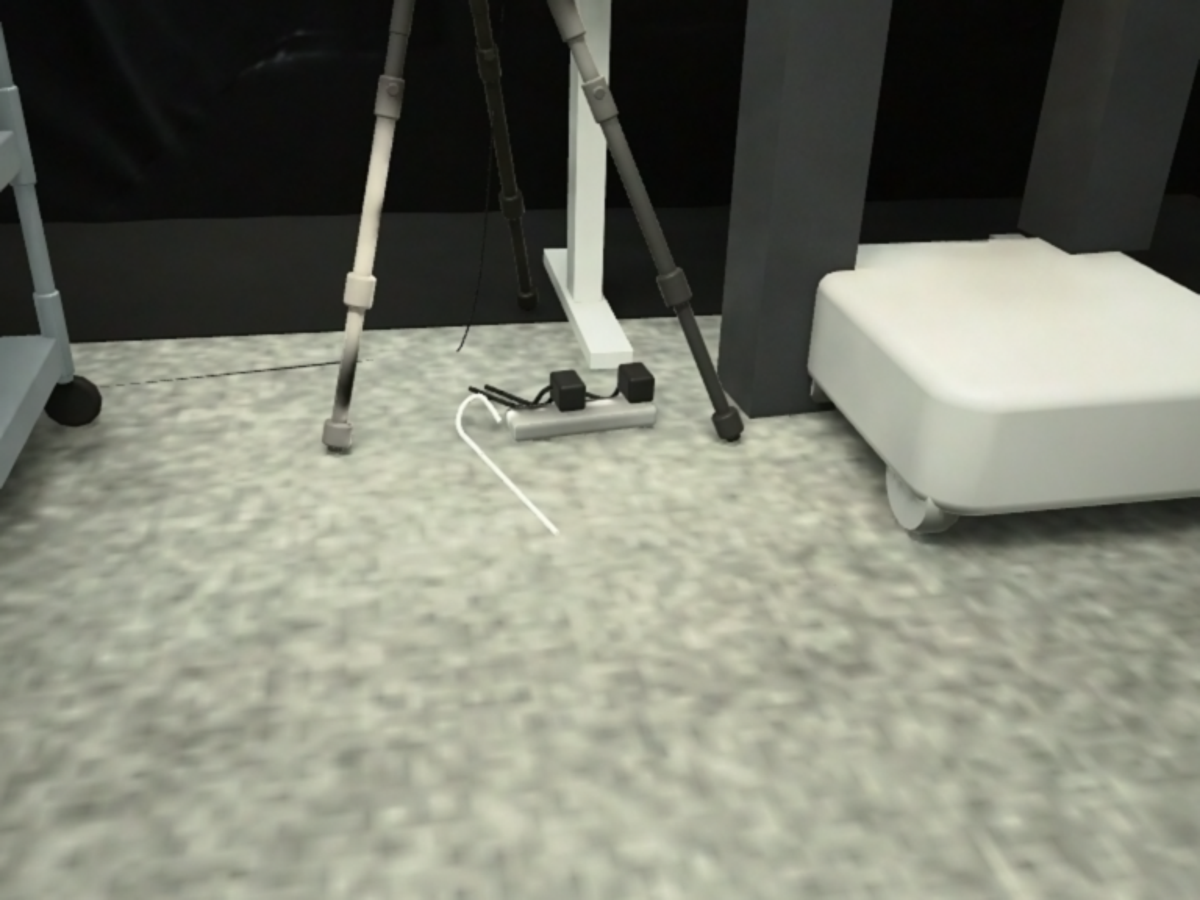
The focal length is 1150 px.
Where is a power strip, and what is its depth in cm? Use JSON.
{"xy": [583, 411], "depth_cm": 166.2}
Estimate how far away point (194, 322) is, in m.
1.980
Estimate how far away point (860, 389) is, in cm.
152.6
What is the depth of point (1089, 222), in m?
1.723
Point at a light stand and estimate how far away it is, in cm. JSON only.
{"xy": [727, 419], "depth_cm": 162.5}
